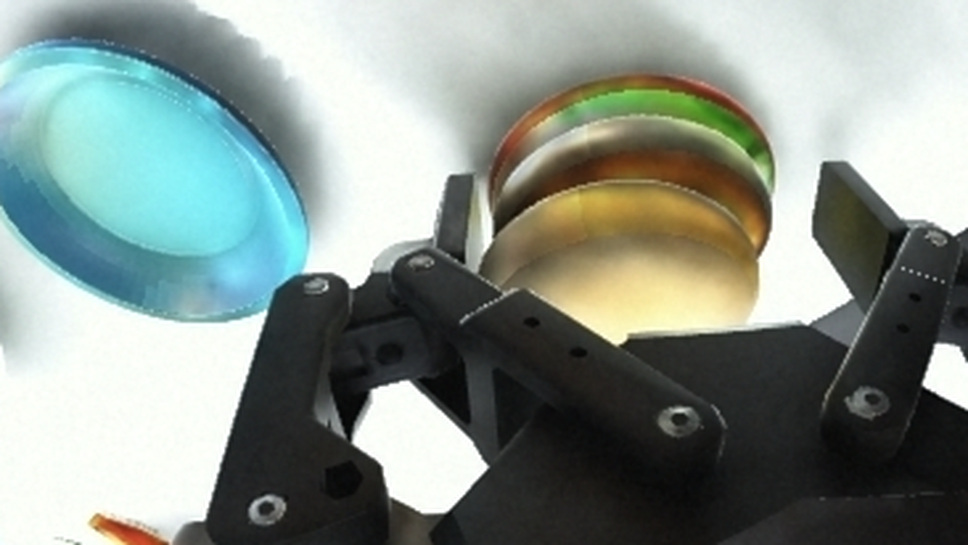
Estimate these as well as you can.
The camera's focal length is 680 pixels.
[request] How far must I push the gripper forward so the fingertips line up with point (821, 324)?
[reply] About 0.024 metres
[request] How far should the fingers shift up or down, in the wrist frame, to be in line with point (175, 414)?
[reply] 0.135 metres down
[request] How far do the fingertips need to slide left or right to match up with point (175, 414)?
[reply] 0.186 metres to the left
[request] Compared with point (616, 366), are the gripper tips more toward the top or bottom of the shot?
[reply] Top
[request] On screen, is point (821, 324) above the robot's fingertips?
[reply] No
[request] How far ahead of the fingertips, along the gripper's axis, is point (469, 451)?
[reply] About 0.048 metres
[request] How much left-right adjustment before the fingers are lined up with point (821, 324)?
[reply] 0.077 metres to the right
